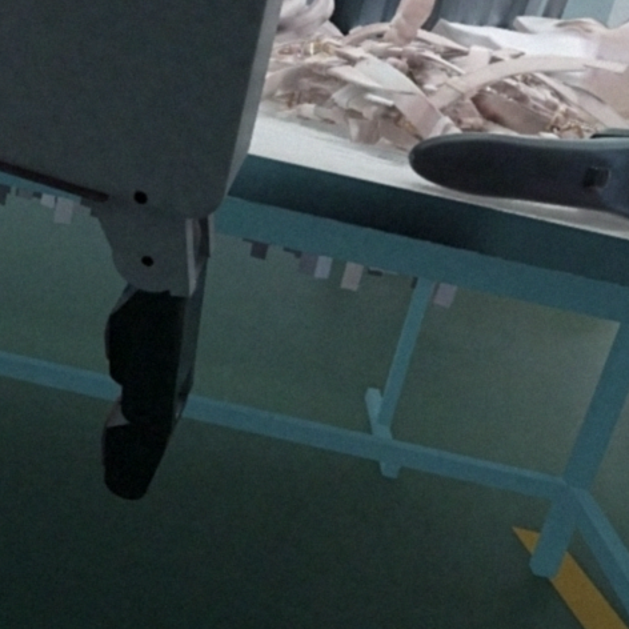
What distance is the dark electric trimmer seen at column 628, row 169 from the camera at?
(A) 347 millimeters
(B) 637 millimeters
(B) 637 millimeters
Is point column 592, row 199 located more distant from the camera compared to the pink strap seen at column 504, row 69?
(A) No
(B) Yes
(A) No
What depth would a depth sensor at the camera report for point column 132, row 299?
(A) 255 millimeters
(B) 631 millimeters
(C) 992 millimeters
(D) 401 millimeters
(D) 401 millimeters
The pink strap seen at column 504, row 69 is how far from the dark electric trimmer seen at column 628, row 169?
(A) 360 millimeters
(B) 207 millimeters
(B) 207 millimeters
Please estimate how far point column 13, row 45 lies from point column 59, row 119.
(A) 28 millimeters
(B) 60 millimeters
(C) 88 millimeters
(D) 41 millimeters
(A) 28 millimeters
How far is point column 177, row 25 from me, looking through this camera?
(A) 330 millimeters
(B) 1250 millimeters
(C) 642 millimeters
(A) 330 millimeters
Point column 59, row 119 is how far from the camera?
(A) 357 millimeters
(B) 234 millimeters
(A) 357 millimeters
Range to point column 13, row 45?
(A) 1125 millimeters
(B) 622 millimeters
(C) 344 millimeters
(C) 344 millimeters
